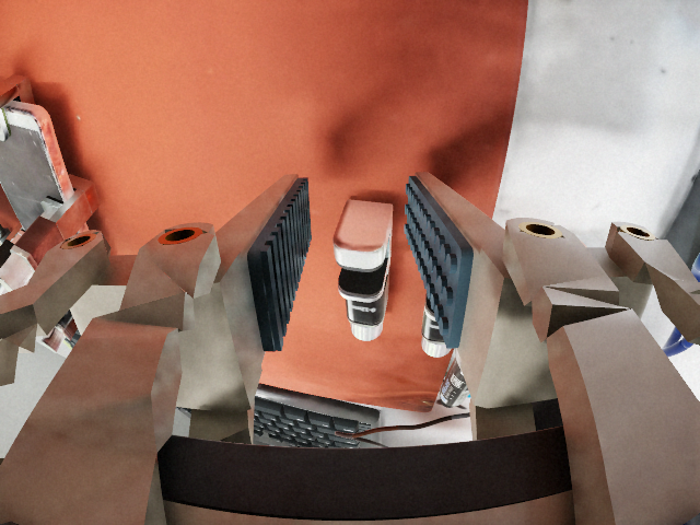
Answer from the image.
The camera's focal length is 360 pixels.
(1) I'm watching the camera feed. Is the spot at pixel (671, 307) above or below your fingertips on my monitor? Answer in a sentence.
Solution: The spot at pixel (671, 307) appears below the fingertips in the image.
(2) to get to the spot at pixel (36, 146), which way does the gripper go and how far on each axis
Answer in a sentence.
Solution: In the tool frame, the spot at pixel (36, 146) is offset from the fingertips by 142 mm left, 29 mm up and 22 mm forward.
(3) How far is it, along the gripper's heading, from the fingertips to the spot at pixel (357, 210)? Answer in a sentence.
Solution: The along-axis distance from the fingertips to the spot at pixel (357, 210) works out to 16 mm.
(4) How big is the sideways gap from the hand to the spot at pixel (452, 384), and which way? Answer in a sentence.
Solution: With respect to the gripper tips, the lateral displacement of the spot at pixel (452, 384) is 55 mm right.
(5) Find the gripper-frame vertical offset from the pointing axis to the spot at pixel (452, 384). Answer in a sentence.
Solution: The gripper's vertical error to the spot at pixel (452, 384), expressed in its own frame, is 112 mm down.
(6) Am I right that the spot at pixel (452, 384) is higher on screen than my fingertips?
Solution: No.
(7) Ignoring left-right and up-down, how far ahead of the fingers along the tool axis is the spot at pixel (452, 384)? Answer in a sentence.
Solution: In the pointing direction, the distance still to close between the jaws and the spot at pixel (452, 384) is 40 mm.
